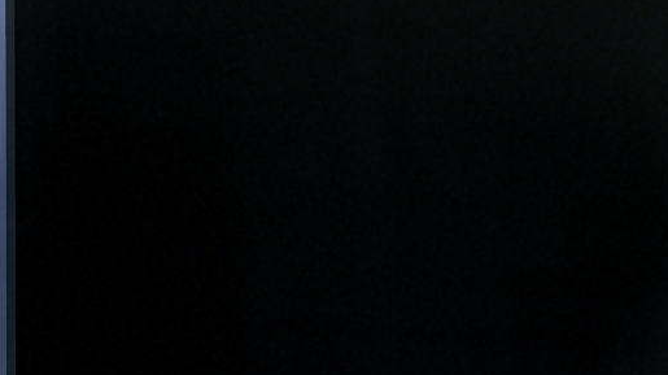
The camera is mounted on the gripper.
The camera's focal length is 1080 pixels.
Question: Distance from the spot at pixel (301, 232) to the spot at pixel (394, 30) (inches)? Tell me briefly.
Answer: 1.0 inches or so.

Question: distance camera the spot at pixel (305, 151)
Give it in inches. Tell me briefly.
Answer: 4.9 inches.

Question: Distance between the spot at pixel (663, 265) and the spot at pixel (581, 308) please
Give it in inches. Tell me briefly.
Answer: My estimate is 0.4 inches.

